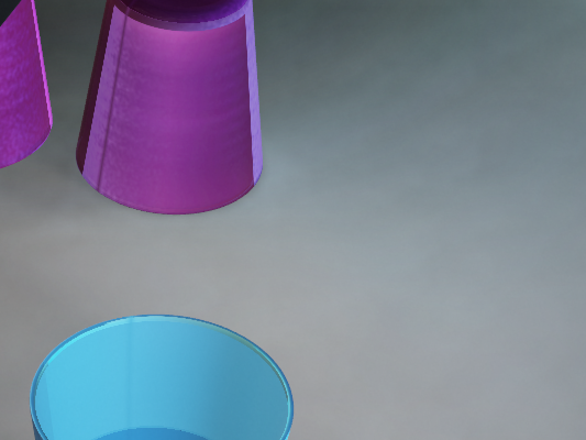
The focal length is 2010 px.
Can you tell how far the purple plastic cup @ (152, 101) is from the camera? No need to be exact. Reply in plain English.

The camera is 0.76 m from the purple plastic cup @ (152, 101).

Distance of pixel (554, 119) from the lens? No need to be exact. Reply in plain English.

0.86 m.

How far away from the viewer does pixel (429, 290) sit? No need to be exact. Reply in plain English.

Its depth is about 0.76 m.

Depth to pixel (340, 88), please. No need to be exact. Reply in plain English.

Its depth is about 0.86 m.

Say the depth of pixel (457, 13). No need to be exact. Reply in plain English.

About 0.92 m.

Next, the distance between pixel (410, 230) and the purple plastic cup @ (152, 101). No need to be exact. Reply in plain English.

Just about 0.11 m.

